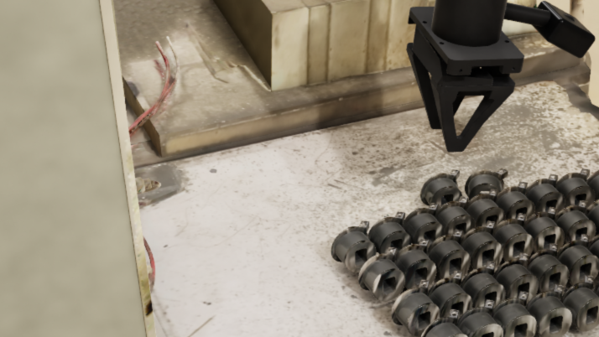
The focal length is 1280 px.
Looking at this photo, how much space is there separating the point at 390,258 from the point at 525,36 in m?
0.44

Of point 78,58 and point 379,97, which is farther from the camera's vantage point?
point 379,97

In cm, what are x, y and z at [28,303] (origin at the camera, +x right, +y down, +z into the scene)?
(-17.6, 8.7, 83.4)

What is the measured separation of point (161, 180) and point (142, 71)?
186mm

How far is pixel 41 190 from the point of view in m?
0.80

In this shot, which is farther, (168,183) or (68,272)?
(168,183)

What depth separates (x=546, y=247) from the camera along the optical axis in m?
1.07

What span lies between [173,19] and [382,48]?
0.865ft

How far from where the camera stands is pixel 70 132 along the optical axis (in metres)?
0.78

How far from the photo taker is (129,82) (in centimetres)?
131.4

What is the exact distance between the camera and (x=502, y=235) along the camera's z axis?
41.66 inches

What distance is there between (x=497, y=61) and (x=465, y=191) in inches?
6.85

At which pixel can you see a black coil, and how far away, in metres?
[480,327], 0.952 metres

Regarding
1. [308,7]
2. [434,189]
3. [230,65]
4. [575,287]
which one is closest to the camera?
[575,287]

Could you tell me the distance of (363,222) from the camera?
1.07 meters

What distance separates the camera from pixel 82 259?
832 millimetres

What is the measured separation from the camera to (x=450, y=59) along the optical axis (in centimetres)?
99.8

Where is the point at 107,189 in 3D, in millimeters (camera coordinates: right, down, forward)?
(-121, 14, 813)
